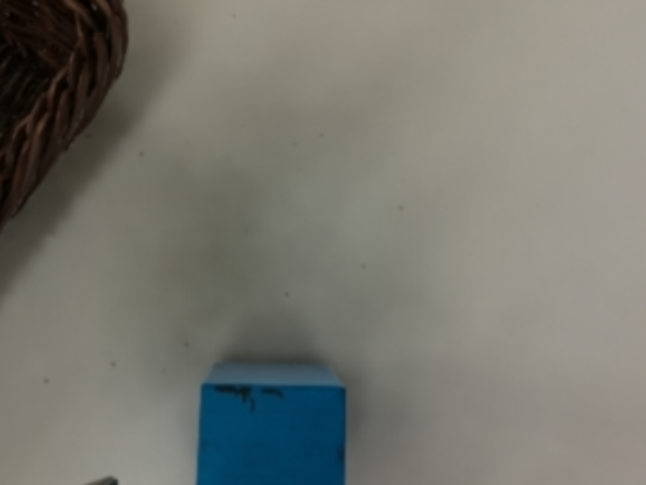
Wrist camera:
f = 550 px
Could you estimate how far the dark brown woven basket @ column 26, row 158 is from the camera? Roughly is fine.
7 in.
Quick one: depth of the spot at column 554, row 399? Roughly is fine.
10 in.
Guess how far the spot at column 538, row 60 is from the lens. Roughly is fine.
11 in.
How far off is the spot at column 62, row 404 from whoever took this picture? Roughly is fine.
9 in.
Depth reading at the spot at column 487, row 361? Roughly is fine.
10 in.
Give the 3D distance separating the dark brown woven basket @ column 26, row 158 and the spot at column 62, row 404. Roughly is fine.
5 in.
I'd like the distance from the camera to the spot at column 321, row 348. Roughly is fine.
10 in.
